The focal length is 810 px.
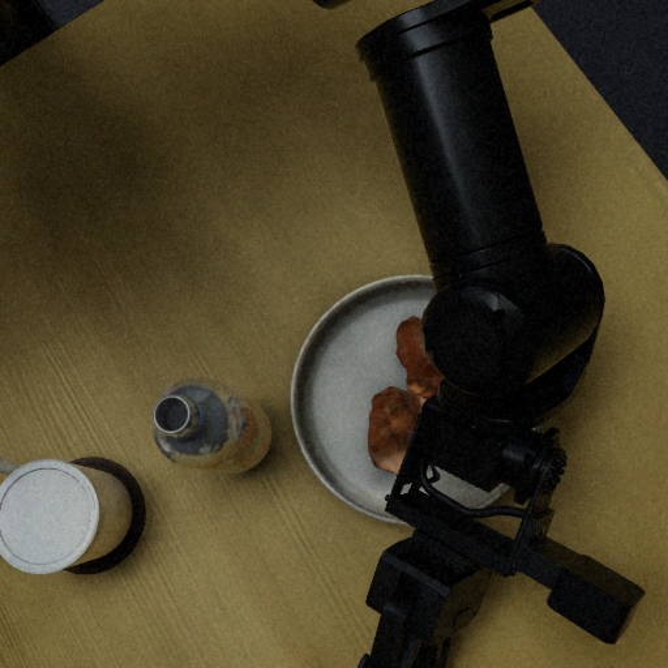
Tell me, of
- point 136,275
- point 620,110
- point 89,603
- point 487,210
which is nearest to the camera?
point 487,210

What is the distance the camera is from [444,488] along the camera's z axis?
0.677m

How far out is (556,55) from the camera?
74.9 cm

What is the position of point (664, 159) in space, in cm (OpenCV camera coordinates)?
(60.5, -31.9, 148.0)

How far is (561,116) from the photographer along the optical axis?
73.7cm

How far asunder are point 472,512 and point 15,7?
652 millimetres

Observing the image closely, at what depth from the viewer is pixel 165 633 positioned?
0.682 m

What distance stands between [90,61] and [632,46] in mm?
1122

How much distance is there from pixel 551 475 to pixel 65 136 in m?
0.555

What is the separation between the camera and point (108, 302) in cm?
74.5

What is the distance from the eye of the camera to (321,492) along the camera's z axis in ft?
2.271

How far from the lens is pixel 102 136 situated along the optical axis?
778 mm

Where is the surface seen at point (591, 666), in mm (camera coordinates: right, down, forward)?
(205, 265, 645)

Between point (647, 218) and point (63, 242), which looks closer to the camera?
point (647, 218)

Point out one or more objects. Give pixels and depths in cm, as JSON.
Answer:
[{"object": "white cup", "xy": [42, 492], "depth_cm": 62.2}, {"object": "dark brown round coaster", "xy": [138, 525], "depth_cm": 69.8}, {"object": "drink bottle", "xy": [209, 425], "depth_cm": 55.0}]

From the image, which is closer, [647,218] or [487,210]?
[487,210]

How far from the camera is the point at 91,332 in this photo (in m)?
0.741

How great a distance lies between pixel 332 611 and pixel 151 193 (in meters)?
0.410
